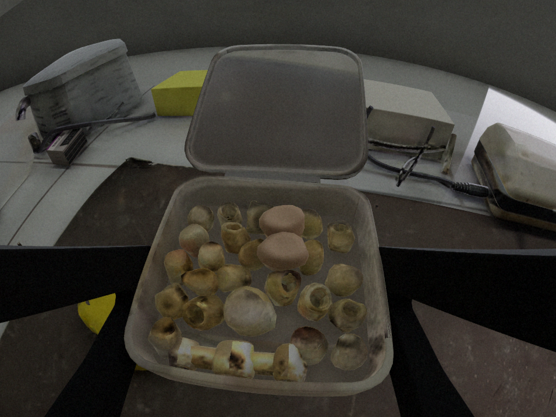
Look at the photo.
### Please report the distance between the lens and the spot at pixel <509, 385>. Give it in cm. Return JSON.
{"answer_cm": 10.6}

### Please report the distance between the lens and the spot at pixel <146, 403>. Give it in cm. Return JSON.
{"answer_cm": 11.3}

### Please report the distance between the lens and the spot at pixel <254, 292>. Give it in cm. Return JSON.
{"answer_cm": 6.3}

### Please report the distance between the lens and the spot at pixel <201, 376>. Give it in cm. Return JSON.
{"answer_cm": 4.6}

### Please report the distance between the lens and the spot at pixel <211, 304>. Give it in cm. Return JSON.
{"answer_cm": 6.3}

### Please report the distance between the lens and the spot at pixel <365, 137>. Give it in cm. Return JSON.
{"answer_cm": 8.8}

